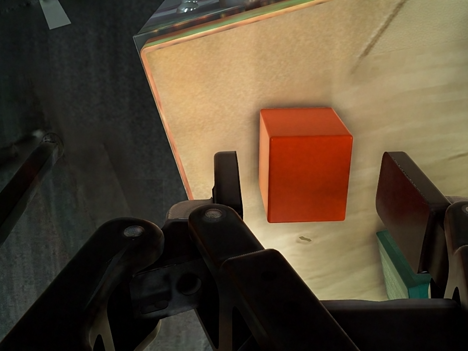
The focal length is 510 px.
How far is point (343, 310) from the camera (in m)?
0.092
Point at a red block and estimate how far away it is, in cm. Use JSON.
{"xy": [293, 183], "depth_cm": 17.0}
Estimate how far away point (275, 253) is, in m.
0.096
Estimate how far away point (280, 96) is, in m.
0.191
